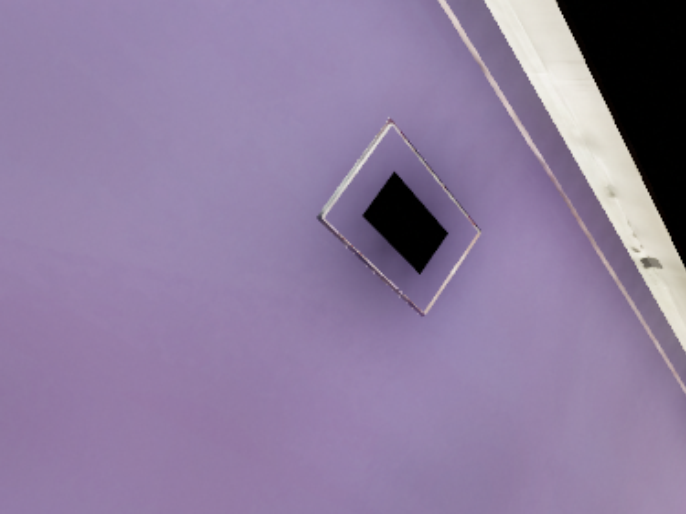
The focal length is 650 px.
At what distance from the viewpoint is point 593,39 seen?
423 mm

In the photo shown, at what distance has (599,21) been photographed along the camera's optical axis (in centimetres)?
42.2

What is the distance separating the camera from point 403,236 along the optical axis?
0.441 m

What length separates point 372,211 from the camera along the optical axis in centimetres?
42.1

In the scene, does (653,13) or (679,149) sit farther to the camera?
(679,149)

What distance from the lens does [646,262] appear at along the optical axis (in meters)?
0.635

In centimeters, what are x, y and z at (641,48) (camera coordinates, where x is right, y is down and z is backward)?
(21.2, -14.8, -45.4)

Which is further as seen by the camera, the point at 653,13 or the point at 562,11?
the point at 653,13

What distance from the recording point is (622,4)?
43.1cm

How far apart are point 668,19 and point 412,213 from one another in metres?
0.237

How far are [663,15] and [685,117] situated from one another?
0.091m

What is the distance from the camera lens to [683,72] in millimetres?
491

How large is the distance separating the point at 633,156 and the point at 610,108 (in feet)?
0.172

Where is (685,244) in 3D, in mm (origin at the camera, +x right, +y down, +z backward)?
(306, -11, -560)

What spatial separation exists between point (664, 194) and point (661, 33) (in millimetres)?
129

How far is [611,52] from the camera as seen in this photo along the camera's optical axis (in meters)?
0.437
